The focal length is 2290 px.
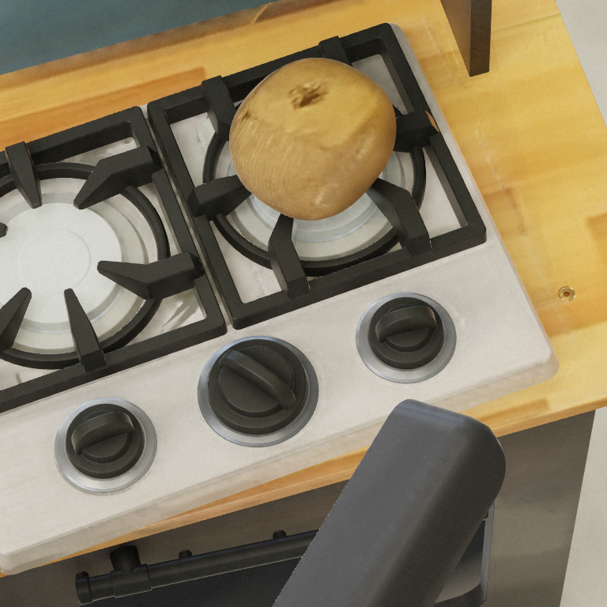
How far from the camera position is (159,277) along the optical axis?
45.45 inches

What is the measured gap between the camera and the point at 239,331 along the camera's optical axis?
45.77 inches

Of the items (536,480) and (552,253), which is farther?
(536,480)

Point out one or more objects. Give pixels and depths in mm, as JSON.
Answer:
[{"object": "hob knob", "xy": [96, 449], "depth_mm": 1120}, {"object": "brown potato", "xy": [340, 127], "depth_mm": 1129}]

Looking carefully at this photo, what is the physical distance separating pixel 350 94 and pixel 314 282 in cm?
9.8

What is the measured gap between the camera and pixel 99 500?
44.29 inches

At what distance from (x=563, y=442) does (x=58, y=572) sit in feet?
0.915

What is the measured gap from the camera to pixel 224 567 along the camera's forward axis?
118.5cm

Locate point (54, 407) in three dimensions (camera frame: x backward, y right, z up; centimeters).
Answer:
(-114.8, -12.5, -5.2)

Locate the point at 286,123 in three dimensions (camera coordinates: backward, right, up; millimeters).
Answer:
(-1130, -8, 89)

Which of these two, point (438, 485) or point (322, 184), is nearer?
point (438, 485)

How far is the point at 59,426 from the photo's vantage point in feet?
3.747

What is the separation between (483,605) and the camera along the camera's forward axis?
56.81 inches

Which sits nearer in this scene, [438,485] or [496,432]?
[438,485]

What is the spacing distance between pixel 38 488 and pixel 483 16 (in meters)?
0.336

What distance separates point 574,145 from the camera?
1221mm

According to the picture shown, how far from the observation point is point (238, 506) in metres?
1.143

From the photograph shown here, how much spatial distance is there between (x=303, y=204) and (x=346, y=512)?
498 millimetres
